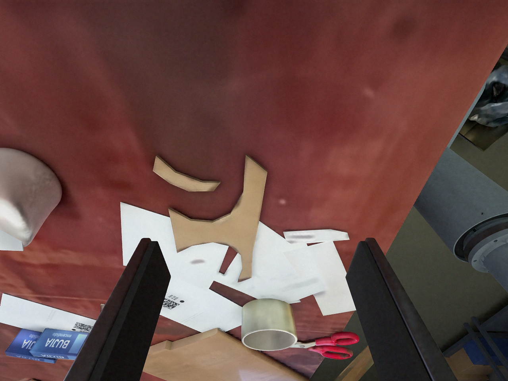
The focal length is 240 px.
Q1. How far is the cut paper near [269, 270] beyond where the jaws currently end, along the gripper axis?
A1. approx. 0.133 metres

Q2. Estimate the distance from the fingertips to the tape roll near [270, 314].
A2. approx. 0.305 metres

Q3. Camera distance of point [395, 229]?
A3. approx. 0.297 metres

Q4. Is the arm lined up on point [249, 80], give or take 0.02 metres? Yes or no?
A4. no

Q5. Which way is the cut paper near [269, 270] from the fingertips, left or right, and how far?
A5. 0.021 metres to the right

